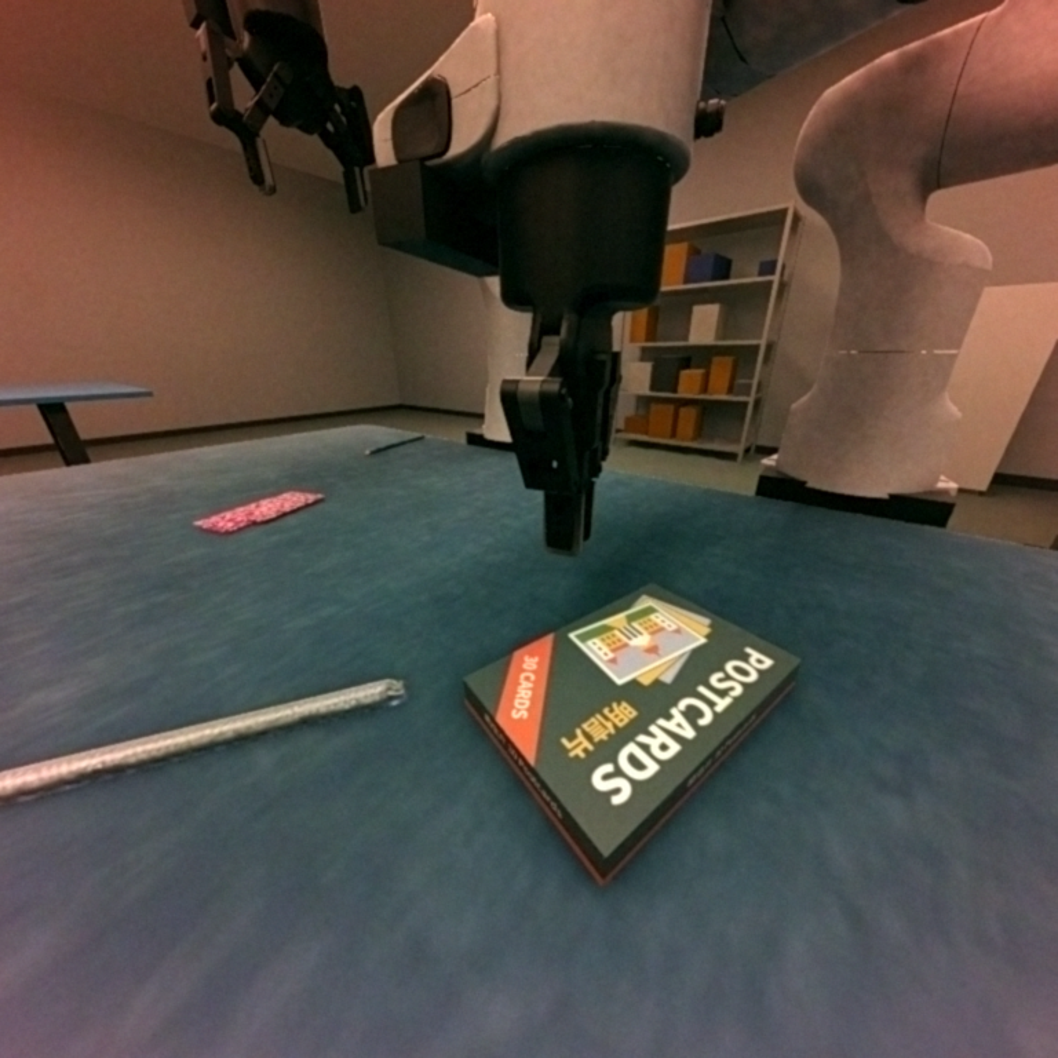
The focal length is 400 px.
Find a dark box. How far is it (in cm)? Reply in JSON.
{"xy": [606, 728], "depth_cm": 16.8}
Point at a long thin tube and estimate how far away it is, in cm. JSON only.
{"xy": [172, 745], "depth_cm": 17.4}
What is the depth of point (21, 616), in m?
0.272
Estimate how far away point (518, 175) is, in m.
0.153
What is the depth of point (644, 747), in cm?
16.0
